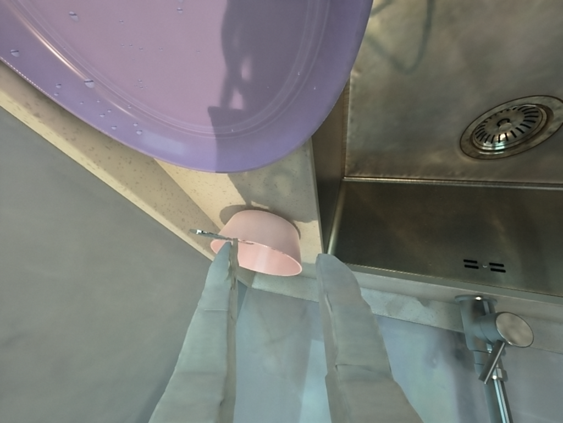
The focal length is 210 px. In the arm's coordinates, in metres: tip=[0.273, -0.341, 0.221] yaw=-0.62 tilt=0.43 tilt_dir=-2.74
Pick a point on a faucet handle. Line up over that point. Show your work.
Faucet handle: at (517, 330)
Going straight down, the gripper lands at: (320, 89)
Offset right in the image ~ 0.299 m
Offset up in the image ~ -0.208 m
Image right, in the arm's axes = (cos(yaw), sin(yaw)) = (cos(-0.62), sin(-0.62)) = (0.814, -0.581)
Image up, in the arm's axes = (-sin(yaw), cos(yaw)) = (0.581, 0.814)
Move = offset right * image right + offset up * image up = 0.299 * (0.814, -0.581) + (-0.208) * (0.581, 0.814) = (0.123, -0.343) m
Goal = tip + move = (0.273, -0.341) + (0.123, -0.343) = (0.396, -0.684) m
Distance to move = sqrt(0.123**2 + (-0.343)**2) = 0.364 m
Lined up before the move (within 0.02 m)? 0.364 >= 0.02, so no
